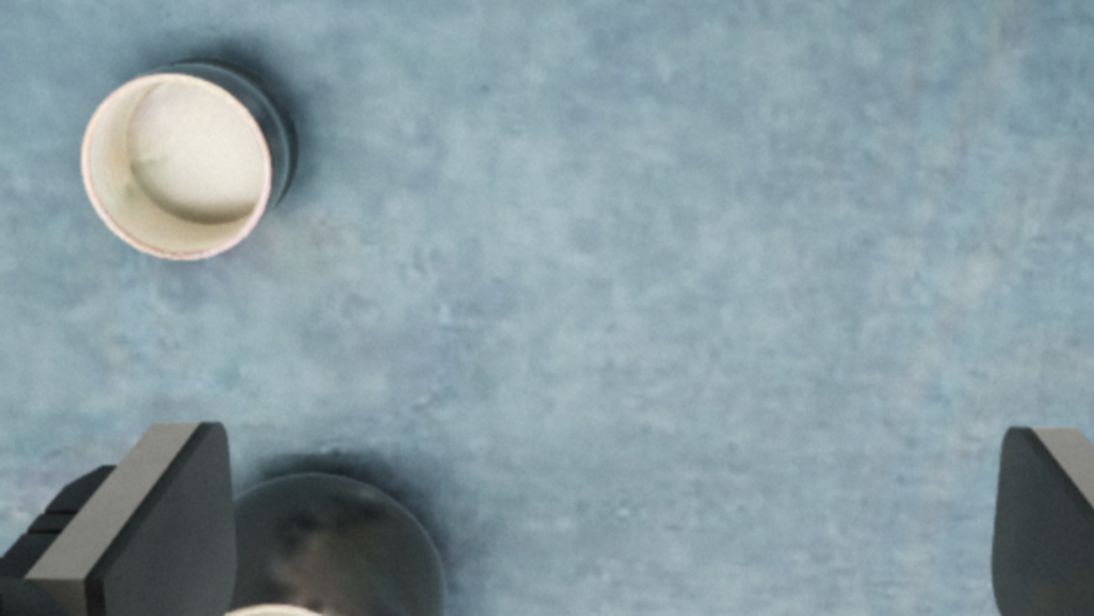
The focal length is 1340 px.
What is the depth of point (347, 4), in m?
0.422
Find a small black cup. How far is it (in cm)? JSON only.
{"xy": [225, 130], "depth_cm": 42.7}
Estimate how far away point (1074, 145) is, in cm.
43.5
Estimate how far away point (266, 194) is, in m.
0.397
